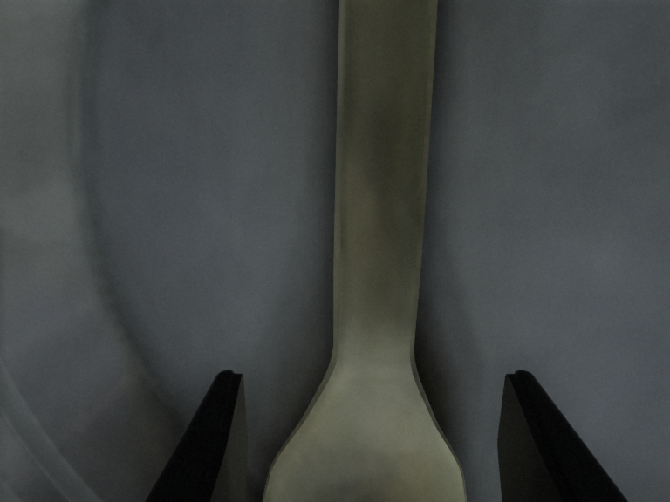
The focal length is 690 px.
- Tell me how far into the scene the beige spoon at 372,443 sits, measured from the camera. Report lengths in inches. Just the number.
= 4.5
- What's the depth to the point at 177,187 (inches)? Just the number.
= 4.0
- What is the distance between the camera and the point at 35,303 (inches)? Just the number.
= 3.9
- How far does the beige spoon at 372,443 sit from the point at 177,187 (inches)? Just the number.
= 2.1
